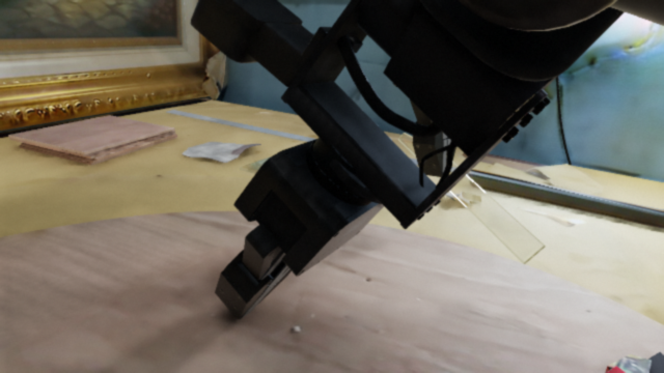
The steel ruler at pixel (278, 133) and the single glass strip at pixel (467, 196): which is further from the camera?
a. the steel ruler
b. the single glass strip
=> a
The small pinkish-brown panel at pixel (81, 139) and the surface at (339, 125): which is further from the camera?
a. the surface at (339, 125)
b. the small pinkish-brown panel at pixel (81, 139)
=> b
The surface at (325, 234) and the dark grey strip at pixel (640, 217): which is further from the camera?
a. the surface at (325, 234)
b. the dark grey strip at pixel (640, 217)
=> b
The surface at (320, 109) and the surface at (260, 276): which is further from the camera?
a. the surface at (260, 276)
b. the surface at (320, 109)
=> a
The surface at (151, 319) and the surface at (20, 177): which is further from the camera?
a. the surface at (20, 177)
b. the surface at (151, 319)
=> a
